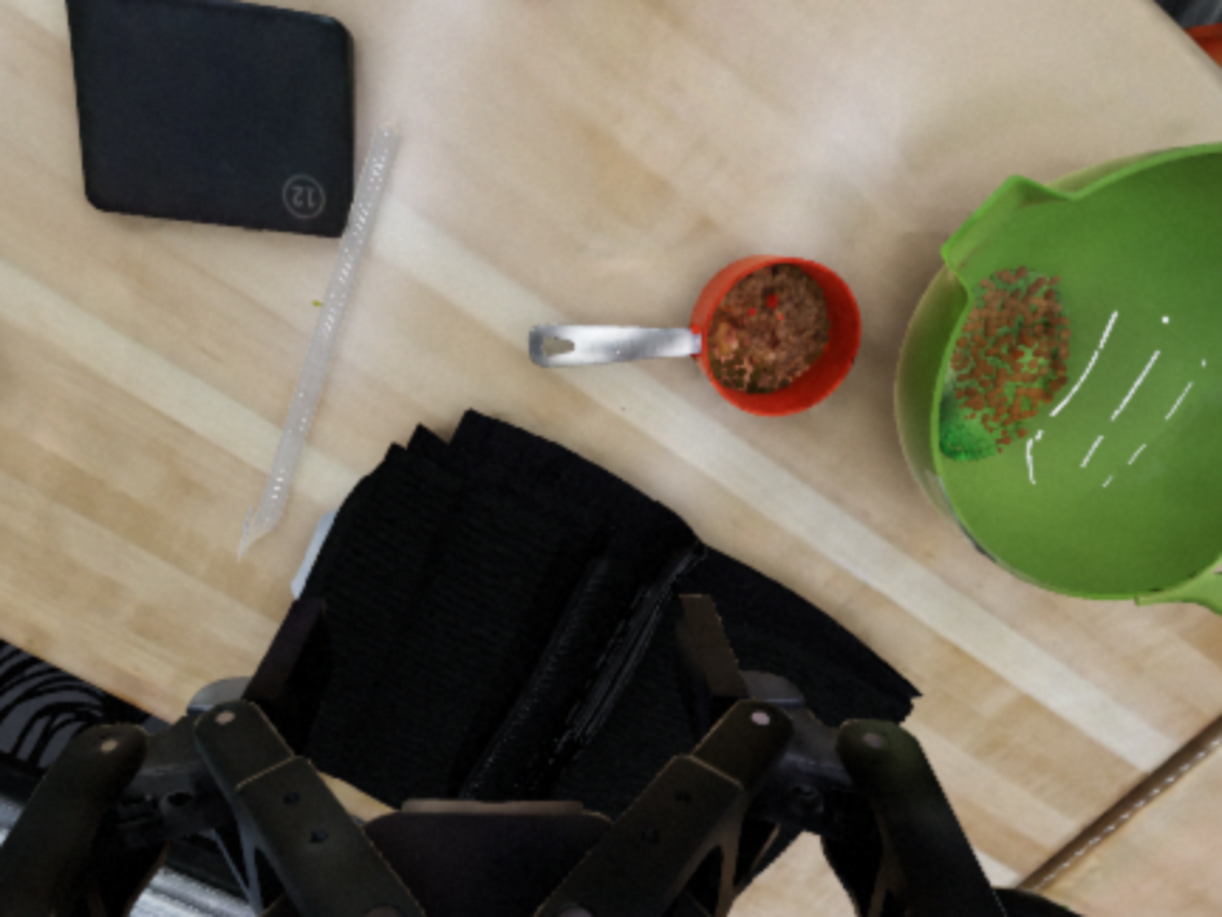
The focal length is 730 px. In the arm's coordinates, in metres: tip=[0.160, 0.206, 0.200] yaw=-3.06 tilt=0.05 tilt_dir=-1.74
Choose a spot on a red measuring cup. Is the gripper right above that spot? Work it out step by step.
Red measuring cup: at (606, 349)
Where the gripper would land: (515, 403)
Offset right in the picture ≈ 0.044 m
Offset up in the picture ≈ 0.035 m
Picture right, in the arm's axes = (cos(yaw), sin(yaw)) = (cos(-3.06), sin(-3.06)) = (-0.997, -0.082)
Picture up, in the arm's axes = (-sin(yaw), cos(yaw)) = (0.082, -0.997)
Move = offset right × picture right + offset up × picture up = 0.044 × (-0.997, -0.082) + 0.035 × (0.082, -0.997) = (-0.041, -0.039) m
New position = tip + move = (0.160, 0.206) + (-0.041, -0.039) = (0.119, 0.167) m
Length of the move = √((-0.041)² + (-0.039)²) = 0.057 m
Lined up (within 0.02 m)? 0.057 ≥ 0.02, so no
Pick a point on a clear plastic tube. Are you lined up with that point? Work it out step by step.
Clear plastic tube: at (326, 338)
Where the gripper would land: (515, 403)
Offset right in the picture ≈ -0.090 m
Offset up in the picture ≈ 0.037 m
Picture right, in the arm's axes = (cos(yaw), sin(yaw)) = (cos(-3.06), sin(-3.06)) = (-0.997, -0.082)
Picture up, in the arm's axes = (-sin(yaw), cos(yaw)) = (0.082, -0.997)
Move = offset right × picture right + offset up × picture up = -0.090 × (-0.997, -0.082) + 0.037 × (0.082, -0.997) = (0.093, -0.030) m
New position = tip + move = (0.160, 0.206) + (0.093, -0.030) = (0.253, 0.176) m
Length of the move = √(0.093² + (-0.030)²) = 0.098 m
Lined up (within 0.02 m)? 0.098 ≥ 0.02, so no
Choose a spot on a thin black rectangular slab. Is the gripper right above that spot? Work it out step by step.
Thin black rectangular slab: at (270, 154)
Where the gripper would land: (515, 403)
Offset right in the picture ≈ -0.109 m
Offset up in the picture ≈ 0.120 m
Picture right, in the arm's axes = (cos(yaw), sin(yaw)) = (cos(-3.06), sin(-3.06)) = (-0.997, -0.082)
Picture up, in the arm's axes = (-sin(yaw), cos(yaw)) = (0.082, -0.997)
Move = offset right × picture right + offset up × picture up = -0.109 × (-0.997, -0.082) + 0.120 × (0.082, -0.997) = (0.119, -0.111) m
New position = tip + move = (0.160, 0.206) + (0.119, -0.111) = (0.279, 0.095) m
Length of the move = √(0.119² + (-0.111)²) = 0.163 m
Lined up (within 0.02 m)? 0.163 ≥ 0.02, so no
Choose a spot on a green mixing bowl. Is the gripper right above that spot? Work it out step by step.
Green mixing bowl: at (1183, 341)
Where the gripper would land: (515, 403)
Offset right in the picture ≈ 0.325 m
Offset up in the picture ≈ 0.036 m
Picture right, in the arm's axes = (cos(yaw), sin(yaw)) = (cos(-3.06), sin(-3.06)) = (-0.997, -0.082)
Picture up, in the arm's axes = (-sin(yaw), cos(yaw)) = (0.082, -0.997)
Move = offset right × picture right + offset up × picture up = 0.325 × (-0.997, -0.082) + 0.036 × (0.082, -0.997) = (-0.321, -0.063) m
New position = tip + move = (0.160, 0.206) + (-0.321, -0.063) = (-0.161, 0.143) m
Length of the move = √((-0.321)² + (-0.063)²) = 0.327 m
Lined up (within 0.02 m)? 0.327 ≥ 0.02, so no
